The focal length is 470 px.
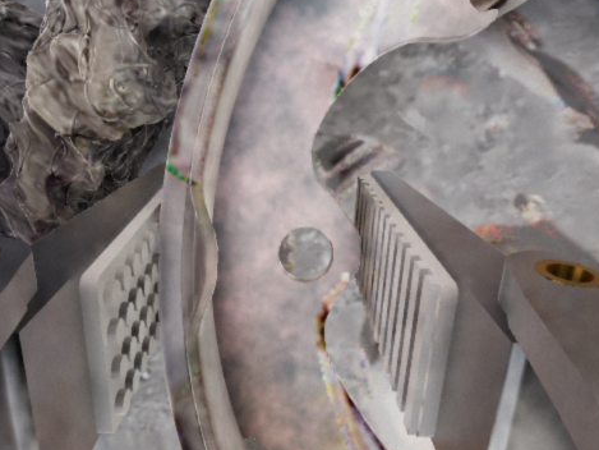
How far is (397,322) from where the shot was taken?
0.067m

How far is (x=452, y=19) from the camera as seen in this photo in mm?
91

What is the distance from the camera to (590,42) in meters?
0.193

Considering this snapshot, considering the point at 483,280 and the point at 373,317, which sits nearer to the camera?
the point at 483,280

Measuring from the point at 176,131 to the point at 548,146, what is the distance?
6.95 inches

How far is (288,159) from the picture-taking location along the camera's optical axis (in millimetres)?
92

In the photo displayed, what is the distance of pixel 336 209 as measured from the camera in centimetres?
9.3

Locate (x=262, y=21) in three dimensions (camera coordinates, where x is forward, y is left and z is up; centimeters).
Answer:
(8.6, 0.7, 3.8)

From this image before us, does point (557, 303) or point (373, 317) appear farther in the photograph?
point (373, 317)

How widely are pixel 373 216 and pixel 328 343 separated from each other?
13.1cm

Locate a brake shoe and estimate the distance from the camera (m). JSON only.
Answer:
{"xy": [263, 51], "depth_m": 0.090}

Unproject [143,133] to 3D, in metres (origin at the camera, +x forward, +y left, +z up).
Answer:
(0.175, 0.059, 0.035)

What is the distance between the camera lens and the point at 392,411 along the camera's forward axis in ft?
0.686

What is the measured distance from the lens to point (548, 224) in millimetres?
201

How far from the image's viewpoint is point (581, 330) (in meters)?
0.035

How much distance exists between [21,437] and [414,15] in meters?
0.091

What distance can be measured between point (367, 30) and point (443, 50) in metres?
0.116

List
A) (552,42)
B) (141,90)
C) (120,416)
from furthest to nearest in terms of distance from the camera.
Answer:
(552,42) → (141,90) → (120,416)
